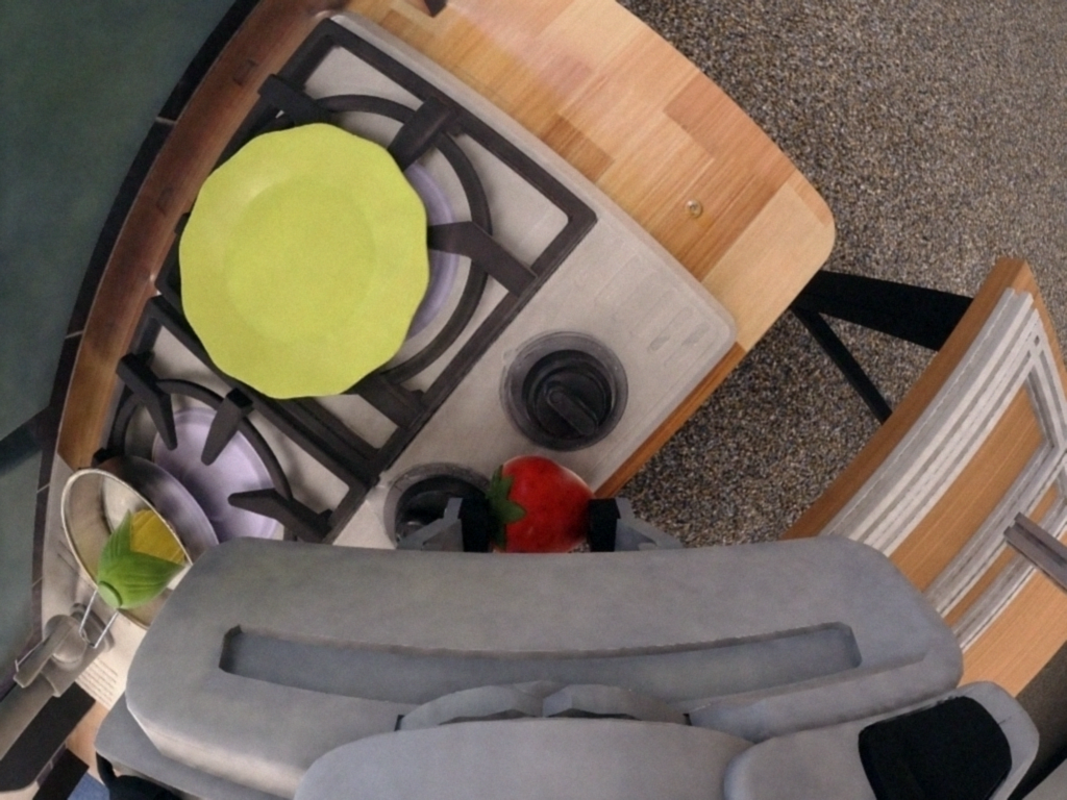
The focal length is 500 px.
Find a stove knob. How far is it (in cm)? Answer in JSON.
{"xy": [569, 381], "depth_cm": 18.0}
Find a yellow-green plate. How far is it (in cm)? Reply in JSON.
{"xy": [323, 299], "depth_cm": 16.0}
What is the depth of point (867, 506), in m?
0.214
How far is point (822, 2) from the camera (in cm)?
55.2
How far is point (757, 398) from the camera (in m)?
0.767
